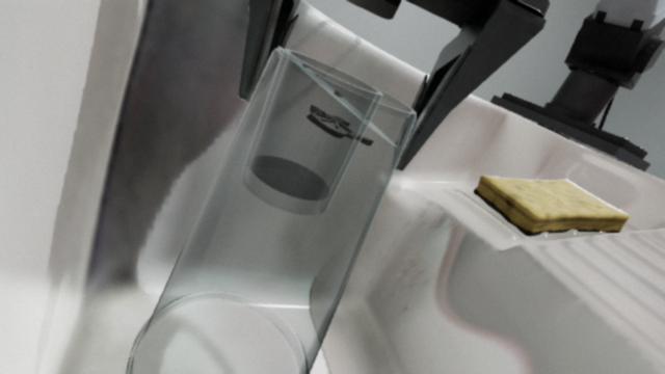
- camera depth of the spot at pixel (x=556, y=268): 21 centimetres
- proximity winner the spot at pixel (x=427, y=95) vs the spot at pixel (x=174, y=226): The spot at pixel (x=427, y=95)
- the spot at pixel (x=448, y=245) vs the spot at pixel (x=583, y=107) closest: The spot at pixel (x=448, y=245)
